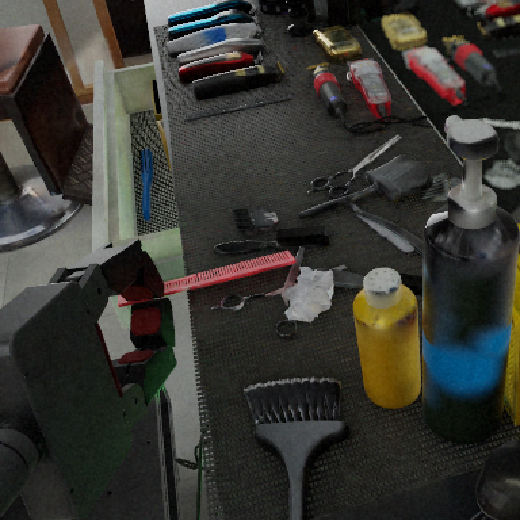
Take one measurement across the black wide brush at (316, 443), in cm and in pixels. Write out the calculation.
Real span ≈ 7.0 cm
Edges: (273, 453), (348, 436)
Span in the image = √((348 − 273)² + (453 − 436)²) = 77 px
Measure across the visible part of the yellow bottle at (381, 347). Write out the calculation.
Real span ≈ 5.5 cm
Edges: (359, 350), (419, 344)
Span in the image = √((419 − 359)² + (350 − 344)²) = 60 px
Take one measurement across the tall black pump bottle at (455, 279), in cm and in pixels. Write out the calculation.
Real span ≈ 7.0 cm
Edges: (422, 278), (515, 281)
Span in the image = √((515 − 422)² + (281 − 278)²) = 93 px
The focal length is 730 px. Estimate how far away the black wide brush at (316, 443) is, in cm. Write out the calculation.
Depth = focal length × real span / span in the image = 730 × 7.0 / 77 = 66.4 cm
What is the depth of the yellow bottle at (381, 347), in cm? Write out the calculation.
Depth = focal length × real span / span in the image = 730 × 5.5 / 60 = 66.9 cm
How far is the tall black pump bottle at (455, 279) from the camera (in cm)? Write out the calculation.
Depth = focal length × real span / span in the image = 730 × 7.0 / 93 = 54.9 cm
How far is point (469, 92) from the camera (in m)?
0.92
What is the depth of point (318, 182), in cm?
100.5
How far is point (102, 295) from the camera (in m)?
0.68
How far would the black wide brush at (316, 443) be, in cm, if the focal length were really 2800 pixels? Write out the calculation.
Depth = focal length × real span / span in the image = 2800 × 7.0 / 77 = 254.5 cm
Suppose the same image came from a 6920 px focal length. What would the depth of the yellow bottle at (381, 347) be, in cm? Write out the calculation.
Depth = focal length × real span / span in the image = 6920 × 5.5 / 60 = 634.3 cm
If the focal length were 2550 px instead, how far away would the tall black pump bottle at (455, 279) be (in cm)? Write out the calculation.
Depth = focal length × real span / span in the image = 2550 × 7.0 / 93 = 191.9 cm
